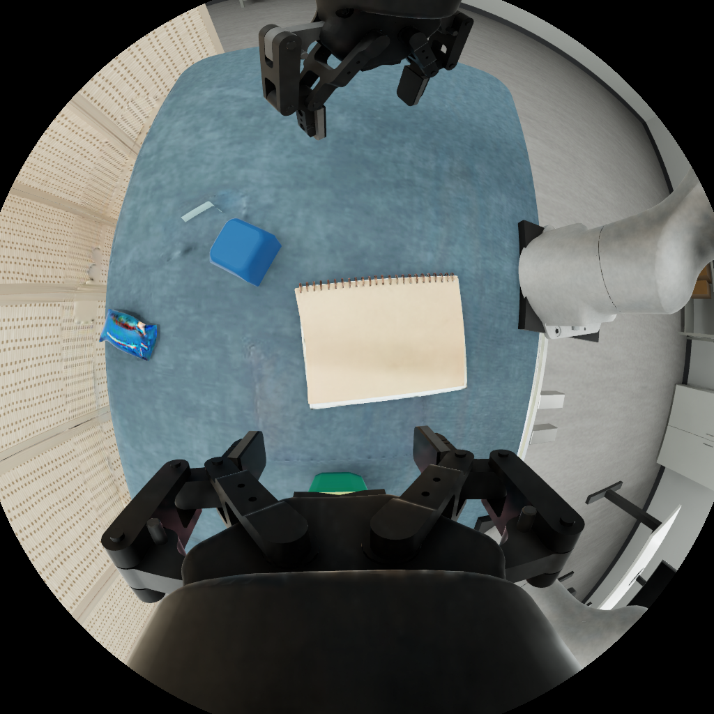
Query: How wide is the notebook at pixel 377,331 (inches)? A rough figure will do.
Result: 8 inches wide.
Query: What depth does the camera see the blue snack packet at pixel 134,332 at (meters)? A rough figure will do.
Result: 0.28 meters from the camera.
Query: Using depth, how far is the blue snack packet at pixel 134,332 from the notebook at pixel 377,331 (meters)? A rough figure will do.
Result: Just about 0.34 meters.
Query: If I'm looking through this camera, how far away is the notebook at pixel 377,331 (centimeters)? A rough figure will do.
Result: 32 centimeters, roughly.
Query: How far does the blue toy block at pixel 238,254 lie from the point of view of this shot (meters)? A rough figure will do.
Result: Somewhere near 0.25 meters.
